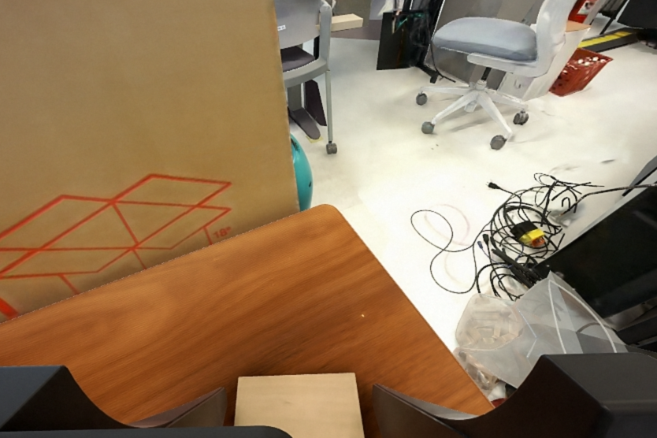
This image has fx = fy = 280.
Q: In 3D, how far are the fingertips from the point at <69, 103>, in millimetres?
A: Around 192mm.
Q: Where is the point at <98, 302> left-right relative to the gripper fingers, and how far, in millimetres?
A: Left 132mm.
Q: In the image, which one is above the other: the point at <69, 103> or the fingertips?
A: The point at <69, 103>.
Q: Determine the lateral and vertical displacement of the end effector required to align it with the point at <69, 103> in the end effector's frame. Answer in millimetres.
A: Left 120mm, then up 141mm.
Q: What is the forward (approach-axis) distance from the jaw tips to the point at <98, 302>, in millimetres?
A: Around 51mm.
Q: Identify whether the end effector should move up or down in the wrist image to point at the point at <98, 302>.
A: Up.
